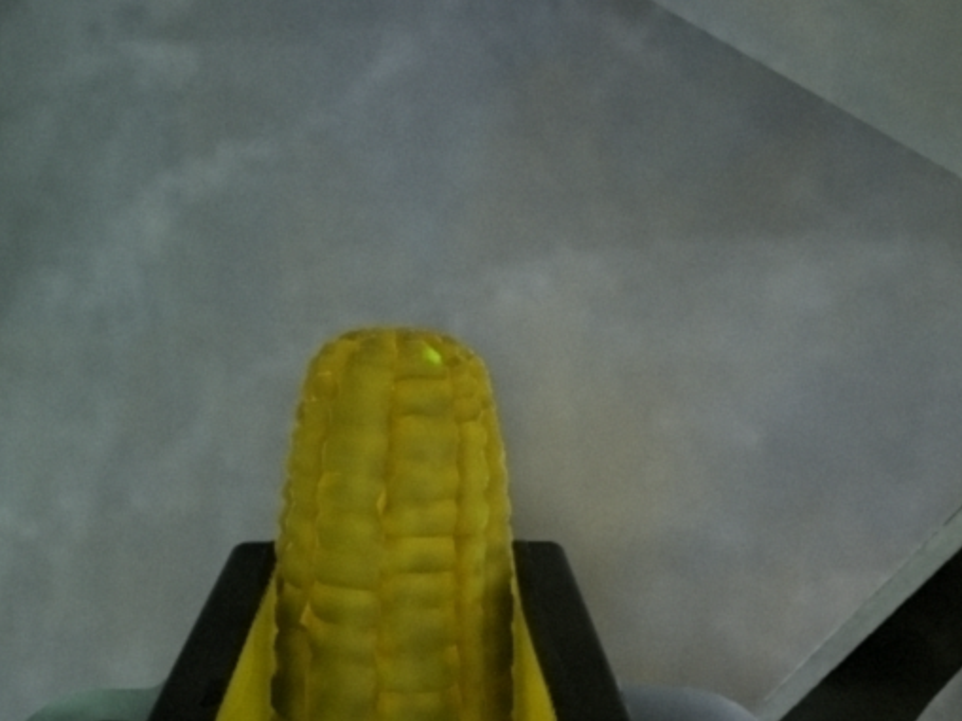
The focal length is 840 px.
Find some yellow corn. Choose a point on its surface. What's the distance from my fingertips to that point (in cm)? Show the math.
Where the fingertips would meet: at (398, 615), depth ≈ 10.9 cm
Yellow corn: at (360, 574), depth ≈ 8.7 cm
Ahead = object depth - fingertip depth = 8.7 - 10.9 = -2.2 cm
Right of the fingertips ≈ -0.3 cm
Down from the fingertips ≈ -1.0 cm
Straight-line distance = √(ahead² + right² + down²) = √((-2.2)² + (-0.3)² + (-1.0)²) = 2.4 cm
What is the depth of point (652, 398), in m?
0.127
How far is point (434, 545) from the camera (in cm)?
8.8
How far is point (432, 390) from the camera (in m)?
0.090
